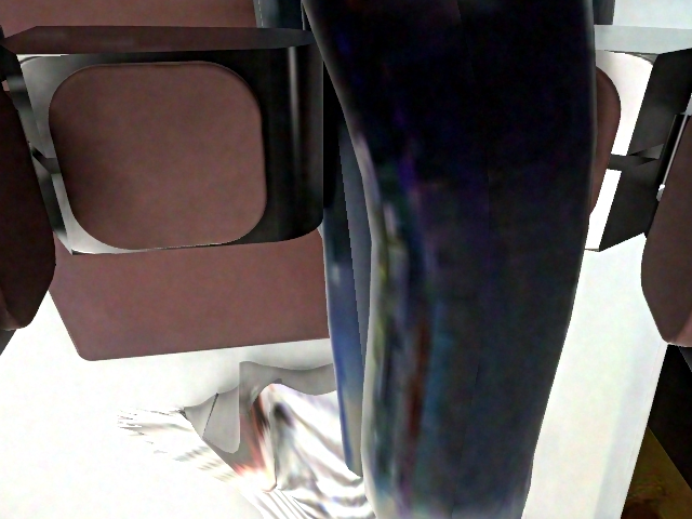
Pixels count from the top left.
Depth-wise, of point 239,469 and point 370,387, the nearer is point 370,387.
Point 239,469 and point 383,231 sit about 0.205 m from each other.
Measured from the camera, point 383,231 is 0.075 m away.
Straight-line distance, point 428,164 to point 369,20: 0.017 m.
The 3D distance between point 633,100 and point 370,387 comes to 0.060 m.
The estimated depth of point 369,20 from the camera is 0.059 m.
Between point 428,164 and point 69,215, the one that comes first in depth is point 428,164.
